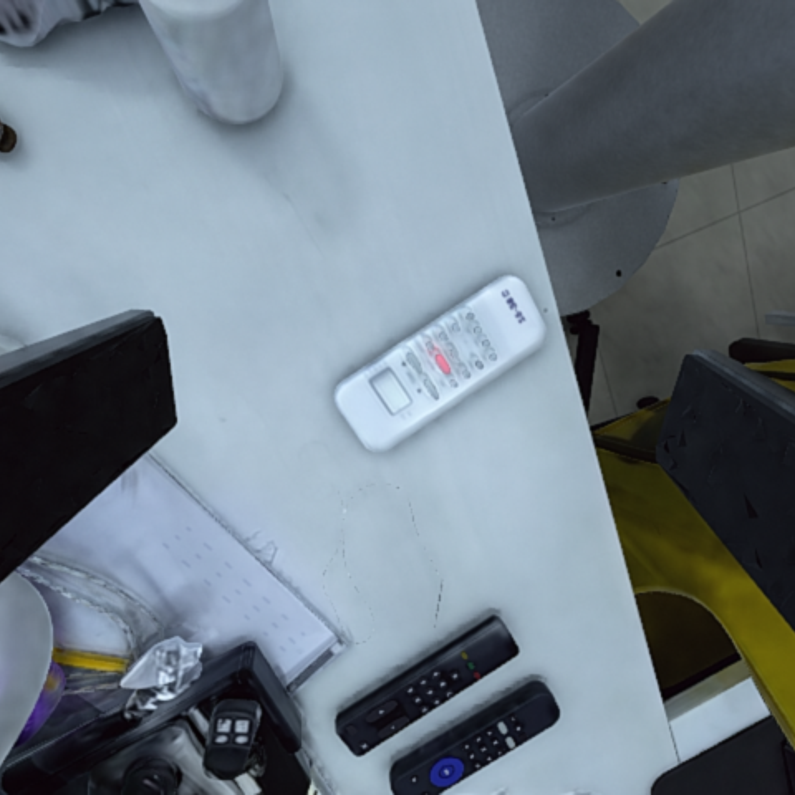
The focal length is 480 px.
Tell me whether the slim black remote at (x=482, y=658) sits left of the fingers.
Nope
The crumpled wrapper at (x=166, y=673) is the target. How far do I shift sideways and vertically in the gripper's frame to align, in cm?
Left: 14.0 cm / down: 20.6 cm
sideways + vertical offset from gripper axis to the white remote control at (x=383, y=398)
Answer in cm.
Left: 2.8 cm / down: 8.0 cm
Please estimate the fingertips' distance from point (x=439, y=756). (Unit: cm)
~38.3 cm
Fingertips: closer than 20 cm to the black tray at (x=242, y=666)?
Nope
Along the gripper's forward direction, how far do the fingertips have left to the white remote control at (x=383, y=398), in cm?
~18.1 cm
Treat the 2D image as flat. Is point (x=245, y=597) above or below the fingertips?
Below
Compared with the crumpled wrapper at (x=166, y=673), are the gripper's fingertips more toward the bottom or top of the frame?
Top
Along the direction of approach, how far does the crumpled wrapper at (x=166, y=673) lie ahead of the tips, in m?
~0.092 m
